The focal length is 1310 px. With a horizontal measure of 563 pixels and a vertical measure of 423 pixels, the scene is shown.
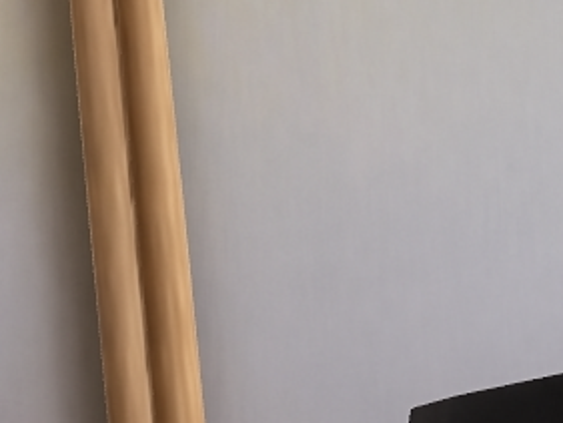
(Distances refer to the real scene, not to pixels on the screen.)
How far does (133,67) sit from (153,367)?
0.041 m

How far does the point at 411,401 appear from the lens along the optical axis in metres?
0.185

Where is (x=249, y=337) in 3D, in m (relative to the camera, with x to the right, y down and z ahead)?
(-0.005, 0.018, 0.184)

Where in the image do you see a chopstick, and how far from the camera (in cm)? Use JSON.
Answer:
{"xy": [165, 201], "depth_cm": 17.7}

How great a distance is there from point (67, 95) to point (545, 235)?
0.070 meters

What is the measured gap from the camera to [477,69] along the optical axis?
18.4 centimetres

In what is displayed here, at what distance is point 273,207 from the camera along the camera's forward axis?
18.4 cm

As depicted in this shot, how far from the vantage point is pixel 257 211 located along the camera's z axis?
0.184m

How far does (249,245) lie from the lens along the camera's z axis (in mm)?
184

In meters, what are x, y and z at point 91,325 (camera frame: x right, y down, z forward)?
(-0.027, 0.016, 0.183)

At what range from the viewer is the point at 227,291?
0.184 meters

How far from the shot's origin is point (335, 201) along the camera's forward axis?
7.24 inches

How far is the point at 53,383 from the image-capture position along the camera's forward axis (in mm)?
183

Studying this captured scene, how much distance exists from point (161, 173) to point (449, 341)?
0.047 meters

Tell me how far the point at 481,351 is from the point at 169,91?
5.7cm
